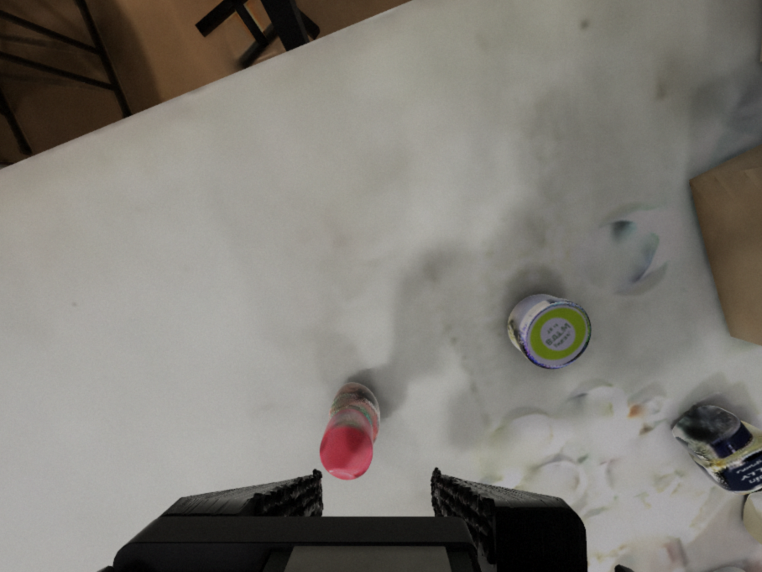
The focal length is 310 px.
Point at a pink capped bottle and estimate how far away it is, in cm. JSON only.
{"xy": [368, 403], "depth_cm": 18.8}
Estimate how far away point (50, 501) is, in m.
0.23
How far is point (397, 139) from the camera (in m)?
0.18
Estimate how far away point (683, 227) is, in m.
0.20
